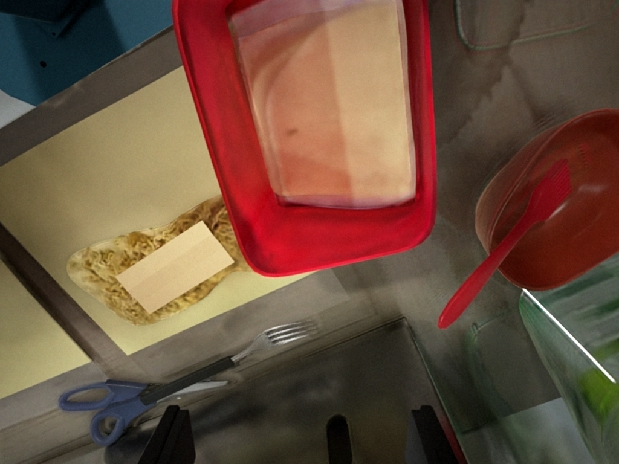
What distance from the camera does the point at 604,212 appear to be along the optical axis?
0.31m

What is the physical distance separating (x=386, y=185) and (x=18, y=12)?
31.98 inches

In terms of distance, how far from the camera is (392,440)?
0.900 feet

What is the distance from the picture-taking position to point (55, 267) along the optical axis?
1.130 ft

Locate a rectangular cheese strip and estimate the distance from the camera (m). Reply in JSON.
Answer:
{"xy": [158, 283], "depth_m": 0.339}

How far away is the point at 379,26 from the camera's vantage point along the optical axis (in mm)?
191

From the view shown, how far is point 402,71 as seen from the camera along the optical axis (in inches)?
7.69

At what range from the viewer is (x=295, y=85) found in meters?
0.22

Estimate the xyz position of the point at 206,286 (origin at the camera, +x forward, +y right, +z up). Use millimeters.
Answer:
(353, -99, -53)

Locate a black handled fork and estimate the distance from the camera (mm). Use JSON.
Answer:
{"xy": [267, 342], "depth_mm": 390}

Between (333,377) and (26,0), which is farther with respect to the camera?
(26,0)

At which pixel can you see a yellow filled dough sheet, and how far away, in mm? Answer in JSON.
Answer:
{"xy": [127, 146], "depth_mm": 303}

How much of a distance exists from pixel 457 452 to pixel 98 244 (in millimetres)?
335

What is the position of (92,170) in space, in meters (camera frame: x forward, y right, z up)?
(0.310, -0.184, 0.052)

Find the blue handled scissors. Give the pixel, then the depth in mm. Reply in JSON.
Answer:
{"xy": [120, 388], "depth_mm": 399}

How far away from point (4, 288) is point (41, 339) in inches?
2.53

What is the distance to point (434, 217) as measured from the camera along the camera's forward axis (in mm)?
209

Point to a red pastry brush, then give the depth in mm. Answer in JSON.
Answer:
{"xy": [547, 186], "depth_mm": 303}

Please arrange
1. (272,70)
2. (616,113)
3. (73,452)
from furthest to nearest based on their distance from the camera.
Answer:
(73,452) > (616,113) > (272,70)

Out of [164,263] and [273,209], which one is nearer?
[273,209]

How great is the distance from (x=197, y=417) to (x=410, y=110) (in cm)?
37.3

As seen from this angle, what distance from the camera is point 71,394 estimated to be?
408 millimetres
